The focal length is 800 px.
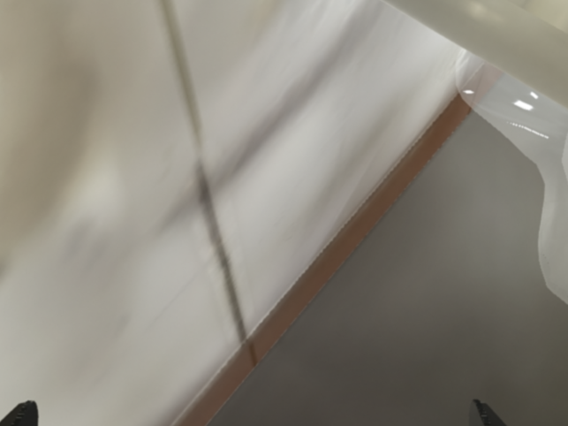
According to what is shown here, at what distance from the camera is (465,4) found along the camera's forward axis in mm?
138

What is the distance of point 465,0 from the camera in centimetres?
13.8

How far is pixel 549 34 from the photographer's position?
133 mm

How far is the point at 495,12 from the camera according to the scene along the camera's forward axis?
0.14 metres

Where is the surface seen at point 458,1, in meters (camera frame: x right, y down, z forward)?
(0.030, -0.037, 0.139)

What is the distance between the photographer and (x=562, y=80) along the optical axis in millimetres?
136

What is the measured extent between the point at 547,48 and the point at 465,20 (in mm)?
15

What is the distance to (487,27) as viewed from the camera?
13.8cm

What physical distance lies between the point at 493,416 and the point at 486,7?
7.2 cm

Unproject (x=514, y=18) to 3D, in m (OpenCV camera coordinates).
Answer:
(0.039, -0.033, 0.135)

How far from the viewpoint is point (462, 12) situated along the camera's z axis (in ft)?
0.46

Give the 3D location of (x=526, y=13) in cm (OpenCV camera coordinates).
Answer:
(4.1, -3.4, 13.4)

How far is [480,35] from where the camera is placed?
5.51 inches

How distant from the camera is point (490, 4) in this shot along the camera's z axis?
136 millimetres
